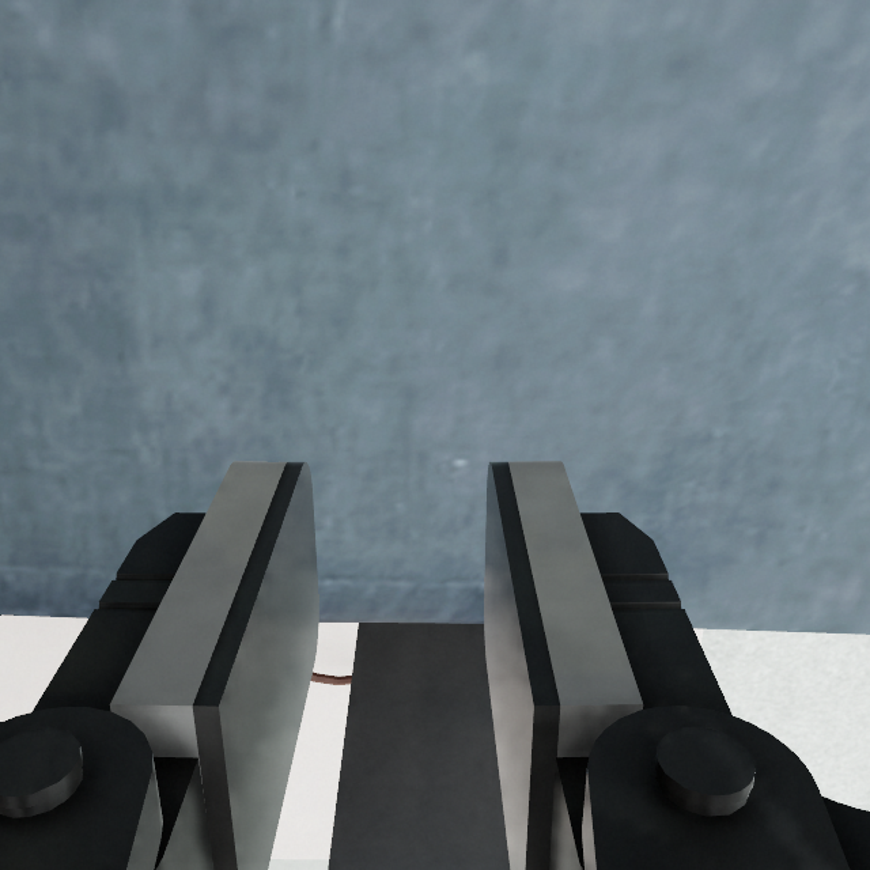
**How far must the jaws travel forward to reach the level of the surface at (621, 401)? Reply in plain English.**
The axial distance from the jaws to the surface at (621, 401) is 144 millimeters.

**How close are the fingertips to the surface at (643, 231), distance-wise? Reply in plain English.**
The distance from the fingertips to the surface at (643, 231) is 153 millimeters.

**Is the surface at (445, 586) less than 100 millimeters from where the fingers end?**
No

**Compute the lateral displacement of the surface at (621, 401) from the center of the fingertips. Reply in plain English.**
To be in line with the surface at (621, 401), the fingertips should slide 50 millimeters right.

